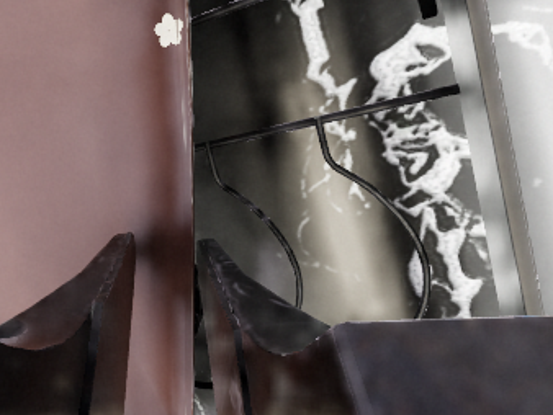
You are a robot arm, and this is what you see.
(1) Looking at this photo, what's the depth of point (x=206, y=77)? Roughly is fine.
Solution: 15cm
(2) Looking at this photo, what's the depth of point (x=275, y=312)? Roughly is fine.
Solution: 9cm
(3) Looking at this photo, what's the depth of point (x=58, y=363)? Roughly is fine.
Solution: 6cm
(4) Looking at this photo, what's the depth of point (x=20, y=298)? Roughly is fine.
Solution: 18cm
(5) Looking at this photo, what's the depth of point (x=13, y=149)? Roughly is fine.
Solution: 15cm
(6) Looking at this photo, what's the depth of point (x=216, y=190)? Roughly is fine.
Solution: 17cm
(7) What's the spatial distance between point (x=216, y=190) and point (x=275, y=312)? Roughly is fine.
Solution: 9cm
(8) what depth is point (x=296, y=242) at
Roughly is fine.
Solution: 17cm
